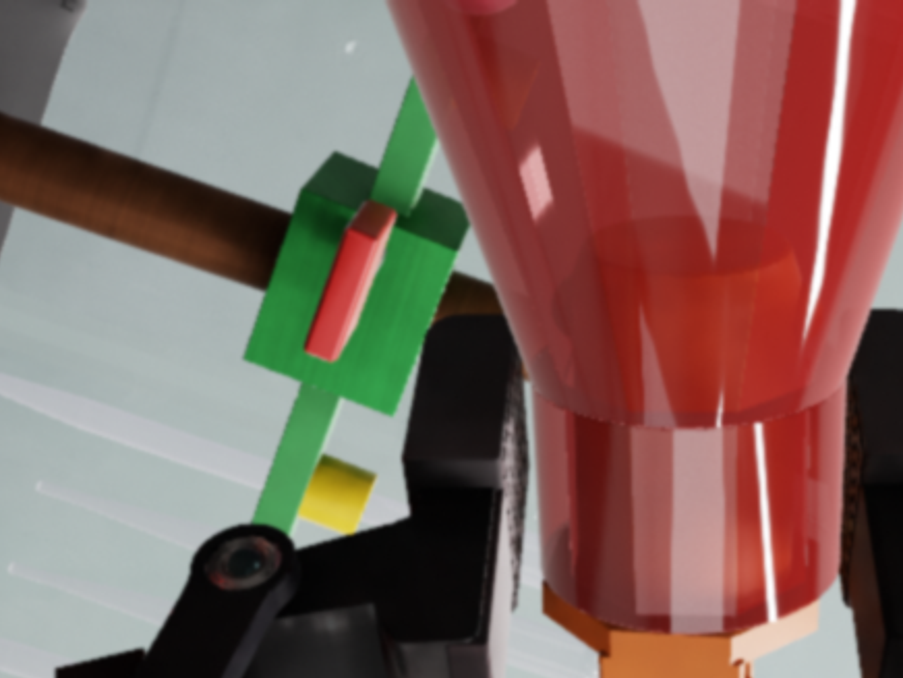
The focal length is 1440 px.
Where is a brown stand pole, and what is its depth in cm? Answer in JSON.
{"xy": [59, 193], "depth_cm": 26.3}
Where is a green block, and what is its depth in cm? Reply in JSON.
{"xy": [377, 291], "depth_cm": 26.3}
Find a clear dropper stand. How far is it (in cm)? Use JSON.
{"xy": [154, 376], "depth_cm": 36.0}
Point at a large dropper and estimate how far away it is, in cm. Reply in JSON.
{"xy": [36, 399], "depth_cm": 37.4}
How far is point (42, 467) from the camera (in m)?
0.79
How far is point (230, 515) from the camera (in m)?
0.80
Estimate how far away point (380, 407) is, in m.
0.27
